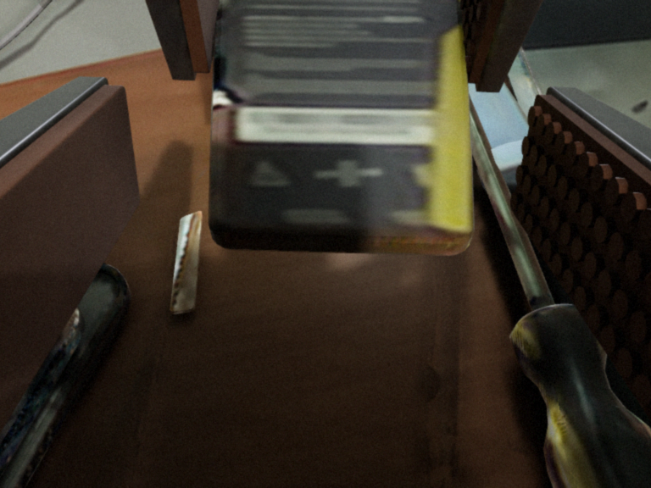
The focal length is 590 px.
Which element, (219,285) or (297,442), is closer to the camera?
(297,442)

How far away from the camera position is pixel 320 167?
99mm

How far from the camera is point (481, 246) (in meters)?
0.159

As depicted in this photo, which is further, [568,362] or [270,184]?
[568,362]

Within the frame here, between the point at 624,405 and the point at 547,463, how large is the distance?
0.020 metres

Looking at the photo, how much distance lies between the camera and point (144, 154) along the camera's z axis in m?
0.174

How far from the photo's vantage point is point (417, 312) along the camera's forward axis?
14.8cm

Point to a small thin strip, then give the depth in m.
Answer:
(187, 243), 0.154 m

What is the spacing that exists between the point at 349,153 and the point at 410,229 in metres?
0.018

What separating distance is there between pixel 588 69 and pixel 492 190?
0.071 meters

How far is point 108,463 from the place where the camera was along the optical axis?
0.126m

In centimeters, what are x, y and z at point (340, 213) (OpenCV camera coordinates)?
(0.2, -0.5, 9.4)

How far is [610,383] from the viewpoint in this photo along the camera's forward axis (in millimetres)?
125

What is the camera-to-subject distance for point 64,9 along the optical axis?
385mm

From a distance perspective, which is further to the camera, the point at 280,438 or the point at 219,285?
the point at 219,285

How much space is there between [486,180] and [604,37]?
88mm

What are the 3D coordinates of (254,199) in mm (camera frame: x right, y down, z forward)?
(-11, -7, 95)

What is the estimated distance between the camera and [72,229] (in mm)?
70

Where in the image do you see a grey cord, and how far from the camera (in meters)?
[10,37], 0.359 meters
